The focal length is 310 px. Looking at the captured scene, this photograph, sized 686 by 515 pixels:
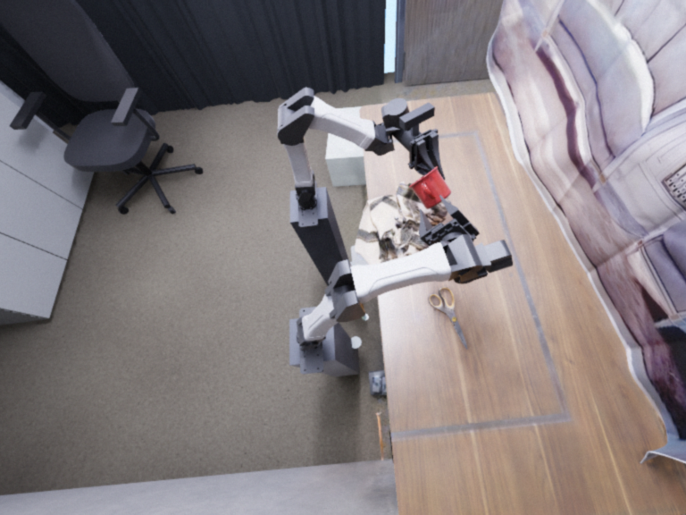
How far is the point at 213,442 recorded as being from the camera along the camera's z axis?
1709 mm

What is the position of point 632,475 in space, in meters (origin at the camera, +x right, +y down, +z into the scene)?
(0.737, 0.551, 0.715)

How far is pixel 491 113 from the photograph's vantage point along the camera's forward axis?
1233 millimetres

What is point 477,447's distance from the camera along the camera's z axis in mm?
793

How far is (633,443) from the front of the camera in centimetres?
73.8

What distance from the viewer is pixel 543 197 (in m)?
1.036

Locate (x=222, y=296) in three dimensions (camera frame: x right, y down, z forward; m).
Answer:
(-0.747, 0.244, 2.038)

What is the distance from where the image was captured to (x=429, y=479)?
0.784 metres

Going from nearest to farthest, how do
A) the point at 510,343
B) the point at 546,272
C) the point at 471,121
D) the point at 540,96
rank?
the point at 510,343 → the point at 546,272 → the point at 540,96 → the point at 471,121

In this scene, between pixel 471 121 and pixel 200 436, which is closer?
pixel 471 121

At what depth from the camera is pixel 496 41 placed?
123.8 centimetres

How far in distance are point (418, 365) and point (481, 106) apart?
3.559 feet

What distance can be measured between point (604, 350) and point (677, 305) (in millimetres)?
256

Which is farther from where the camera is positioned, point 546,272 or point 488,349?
point 546,272

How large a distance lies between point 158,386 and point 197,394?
0.245 metres

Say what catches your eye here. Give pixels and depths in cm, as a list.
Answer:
- red cup [426, 195]: 79.2 cm

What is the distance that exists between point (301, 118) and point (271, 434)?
5.226 feet

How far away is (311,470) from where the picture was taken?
4.938 ft
